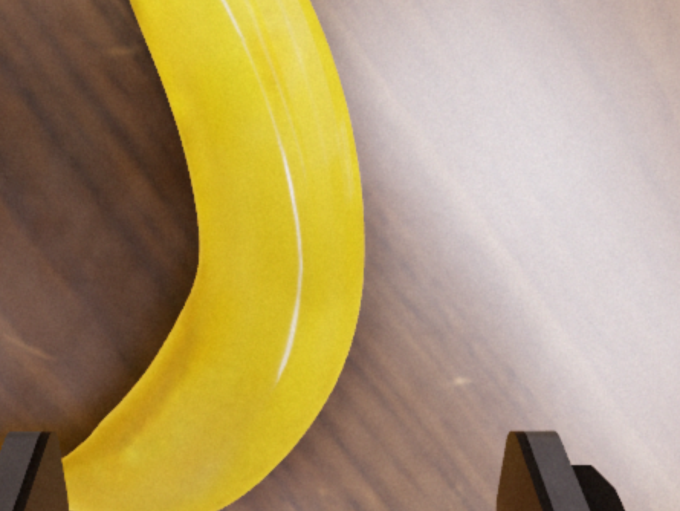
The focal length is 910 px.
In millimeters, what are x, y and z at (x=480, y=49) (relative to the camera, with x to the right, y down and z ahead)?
(31, -46, 206)

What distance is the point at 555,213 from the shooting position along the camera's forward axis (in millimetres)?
218

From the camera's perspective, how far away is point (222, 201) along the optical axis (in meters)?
0.181

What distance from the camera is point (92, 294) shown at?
0.215 meters

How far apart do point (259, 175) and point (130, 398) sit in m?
0.061

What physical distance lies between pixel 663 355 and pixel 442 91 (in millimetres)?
87

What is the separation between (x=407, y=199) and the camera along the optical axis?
214mm

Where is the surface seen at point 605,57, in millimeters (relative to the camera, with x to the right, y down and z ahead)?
(59, -44, 209)

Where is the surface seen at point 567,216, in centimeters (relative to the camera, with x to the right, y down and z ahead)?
(5.3, -0.9, 21.8)

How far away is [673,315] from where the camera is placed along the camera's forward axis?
0.227 meters

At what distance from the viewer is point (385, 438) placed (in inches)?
9.06

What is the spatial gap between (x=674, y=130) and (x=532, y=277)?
0.046m

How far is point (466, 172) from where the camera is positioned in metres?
0.213

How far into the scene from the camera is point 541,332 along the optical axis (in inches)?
8.88

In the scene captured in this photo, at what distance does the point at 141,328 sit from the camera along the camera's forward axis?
21.8 centimetres
